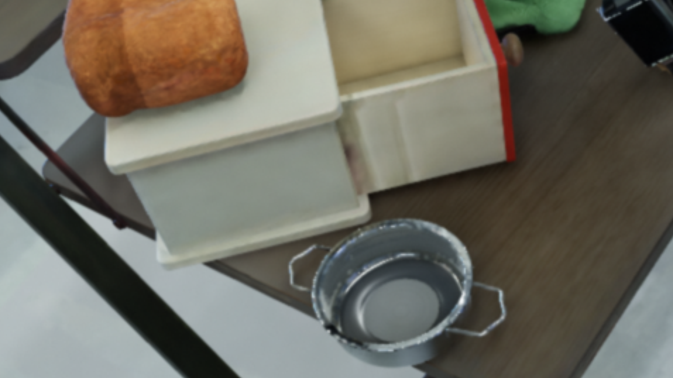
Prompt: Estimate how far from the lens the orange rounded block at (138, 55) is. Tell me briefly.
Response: 698 millimeters.

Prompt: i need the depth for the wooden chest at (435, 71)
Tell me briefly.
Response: I'd say 859 millimeters.

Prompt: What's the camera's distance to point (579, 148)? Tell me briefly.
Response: Roughly 793 millimeters.

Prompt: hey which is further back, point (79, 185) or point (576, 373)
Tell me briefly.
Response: That would be point (79, 185).

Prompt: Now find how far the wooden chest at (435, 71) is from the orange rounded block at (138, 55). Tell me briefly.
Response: approx 248 millimeters

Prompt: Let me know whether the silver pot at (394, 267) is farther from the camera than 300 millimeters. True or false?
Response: true

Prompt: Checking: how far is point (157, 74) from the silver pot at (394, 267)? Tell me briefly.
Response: roughly 196 millimeters

